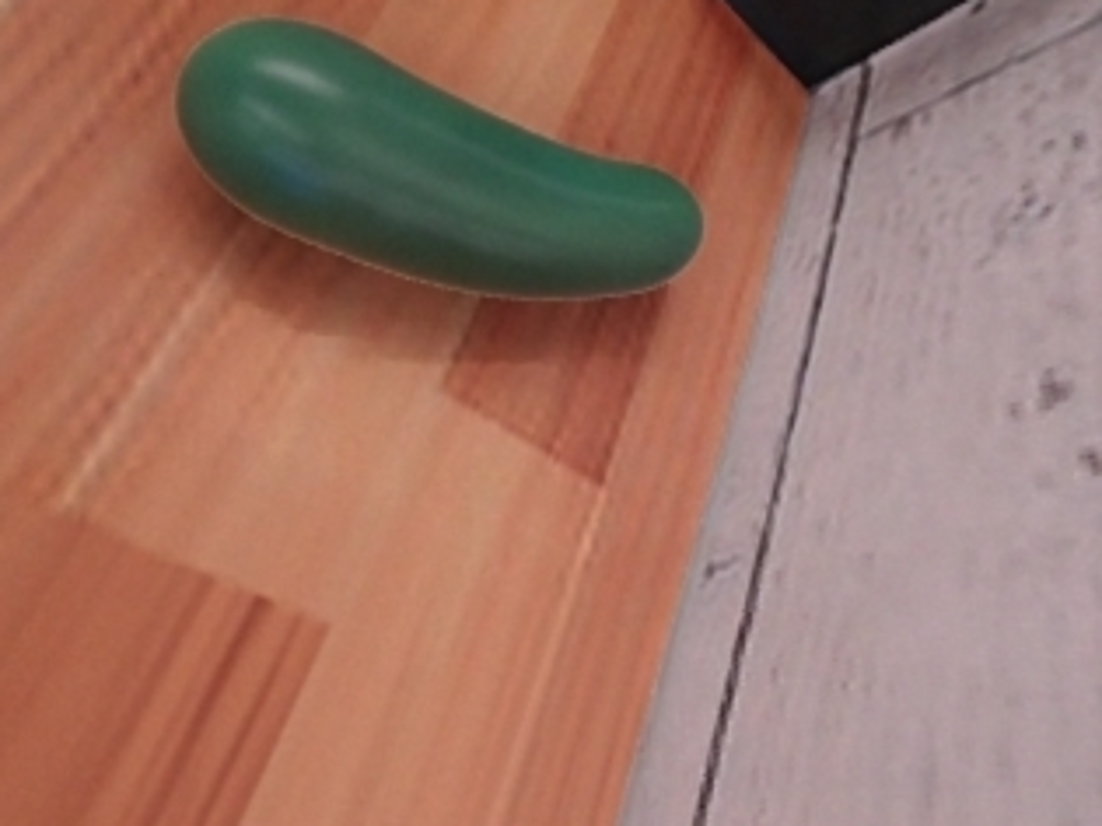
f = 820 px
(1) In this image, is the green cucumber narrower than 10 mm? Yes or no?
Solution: No
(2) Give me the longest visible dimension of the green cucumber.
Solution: Roughly 62 mm
